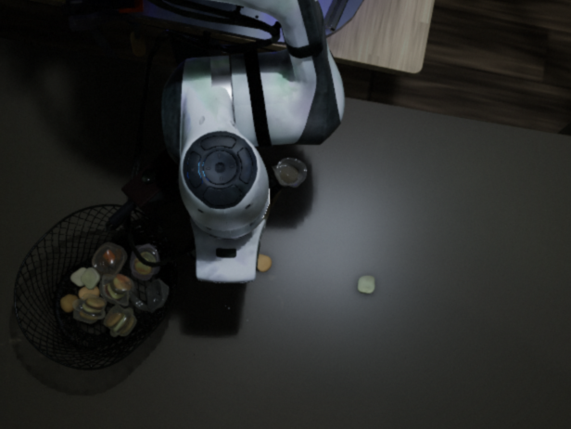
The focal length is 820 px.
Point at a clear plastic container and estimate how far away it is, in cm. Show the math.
Location: (108, 253)
Opposite edges: (97, 248), (119, 270)
Apparent size = sqrt((119 - 97)^2 + (270 - 248)^2) = 31 px
Real size ≈ 4.0 cm
Depth = focal length * real size / apparent size = 820 * 4.0 / 31 = 105.8 cm
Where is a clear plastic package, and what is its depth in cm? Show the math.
Location: (95, 309)
Opposite edges: (72, 306), (104, 310)
Apparent size = sqrt((104 - 72)^2 + (310 - 306)^2) = 32 px
Real size ≈ 4.1 cm
Depth = focal length * real size / apparent size = 820 * 4.1 / 32 = 105.1 cm
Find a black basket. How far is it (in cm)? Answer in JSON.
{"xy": [60, 315], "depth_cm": 105.4}
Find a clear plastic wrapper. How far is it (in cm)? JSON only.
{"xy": [152, 305], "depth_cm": 106.0}
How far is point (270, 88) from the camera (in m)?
0.806
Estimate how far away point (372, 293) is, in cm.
110.2
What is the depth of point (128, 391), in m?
1.043
